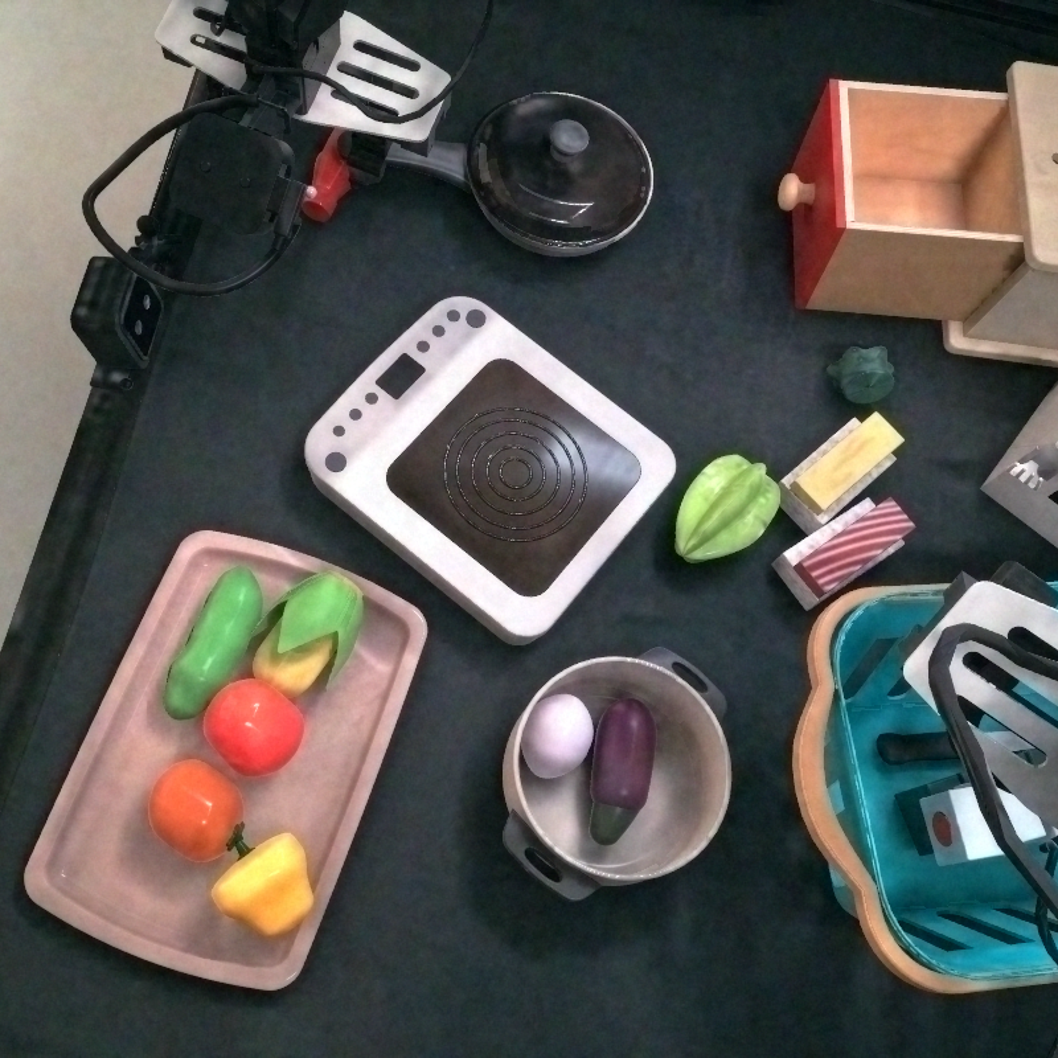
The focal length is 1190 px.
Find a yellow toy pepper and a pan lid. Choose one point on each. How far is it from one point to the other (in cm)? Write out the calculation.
Yellow toy pepper: at (246, 890), depth ≈ 56.8 cm
Pan lid: at (512, 160), depth ≈ 74.0 cm
Offset in the image plane ≈ 42.3 cm
Depth offset = 74.0 - 56.8 = 17.2 cm
Distance = √(offset in the image plane² + depth offset²) = √(42.3² + 17.2²) = 45.7 cm
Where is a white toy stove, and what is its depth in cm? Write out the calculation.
Pixel: (418, 448)
Edges: (369, 366), (606, 560)
Apparent size = √((606 - 369)² + (560 - 366)²) = 306 px
Real size ≈ 17.8 cm
Distance = focal length · real size / apparent size = 1190 · 17.8 / 306 = 69.2 cm
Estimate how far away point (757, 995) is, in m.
0.63
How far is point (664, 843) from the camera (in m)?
0.65
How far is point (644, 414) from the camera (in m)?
0.74
